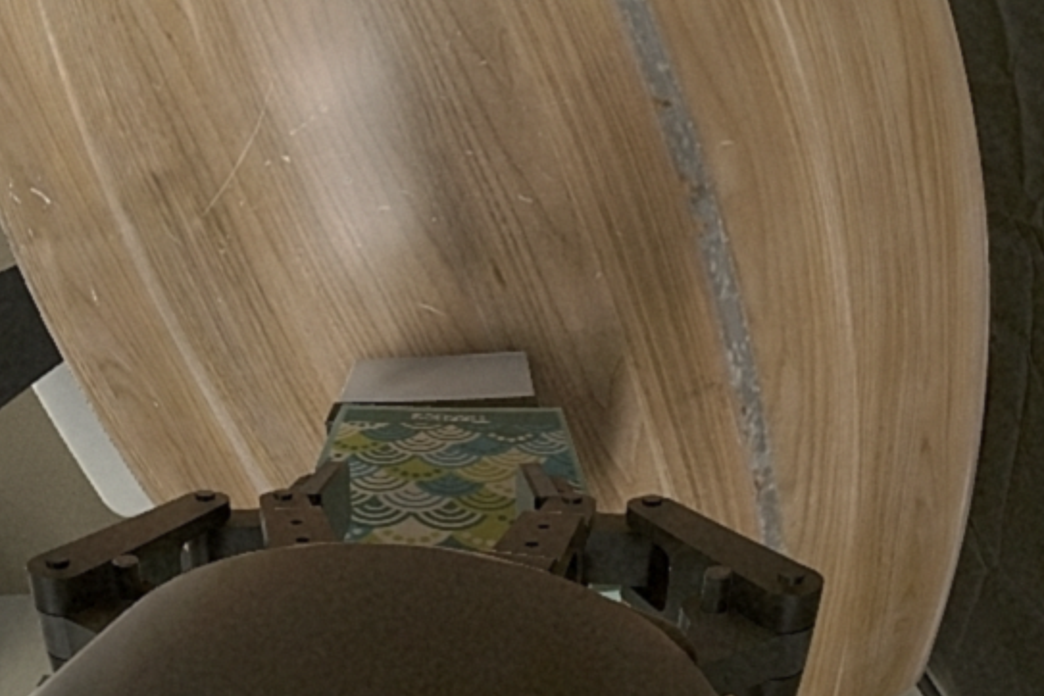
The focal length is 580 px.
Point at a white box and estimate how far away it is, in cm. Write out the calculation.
Position in the image: (437, 381)
Opposite edges: (346, 382), (530, 373)
Apparent span = sqrt((530 - 346)**2 + (382 - 373)**2) = 184 px
Actual span ~ 10.9 cm
Distance = focal length * actual span / apparent span = 580 * 10.9 / 184 = 34.4 cm
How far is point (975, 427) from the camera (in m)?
0.387
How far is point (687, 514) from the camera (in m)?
0.111
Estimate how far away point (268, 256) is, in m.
0.348
